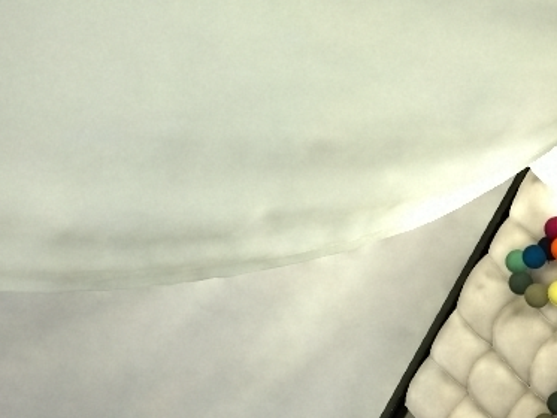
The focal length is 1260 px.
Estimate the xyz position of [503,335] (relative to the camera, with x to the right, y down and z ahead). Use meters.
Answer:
(0.265, 0.148, 1.477)

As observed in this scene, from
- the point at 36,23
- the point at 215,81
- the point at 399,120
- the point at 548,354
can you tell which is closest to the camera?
the point at 36,23

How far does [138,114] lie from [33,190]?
7.9 centimetres

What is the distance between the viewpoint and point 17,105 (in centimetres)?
73.5

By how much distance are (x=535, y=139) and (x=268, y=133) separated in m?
0.259

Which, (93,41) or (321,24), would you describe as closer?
(93,41)

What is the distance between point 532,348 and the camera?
145.2 cm

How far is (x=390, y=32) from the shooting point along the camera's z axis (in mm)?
859

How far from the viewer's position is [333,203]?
3.003 ft

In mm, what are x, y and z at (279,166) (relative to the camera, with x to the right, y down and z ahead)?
(1, -29, 869)

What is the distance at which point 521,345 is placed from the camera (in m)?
1.458

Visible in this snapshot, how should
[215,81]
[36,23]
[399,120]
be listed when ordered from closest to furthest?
[36,23], [215,81], [399,120]

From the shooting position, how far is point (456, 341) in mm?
1532

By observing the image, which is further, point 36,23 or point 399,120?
point 399,120

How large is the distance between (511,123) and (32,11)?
1.325ft

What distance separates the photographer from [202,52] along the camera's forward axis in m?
0.783

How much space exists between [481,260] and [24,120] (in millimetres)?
894

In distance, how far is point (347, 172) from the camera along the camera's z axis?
0.911 m

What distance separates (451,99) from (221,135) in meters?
0.192

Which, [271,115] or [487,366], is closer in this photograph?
[271,115]

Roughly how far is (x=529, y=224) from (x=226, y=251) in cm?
68.4

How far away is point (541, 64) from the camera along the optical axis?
0.944 m

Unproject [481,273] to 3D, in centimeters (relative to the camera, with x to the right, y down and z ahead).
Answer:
(24.6, 7.9, 152.2)
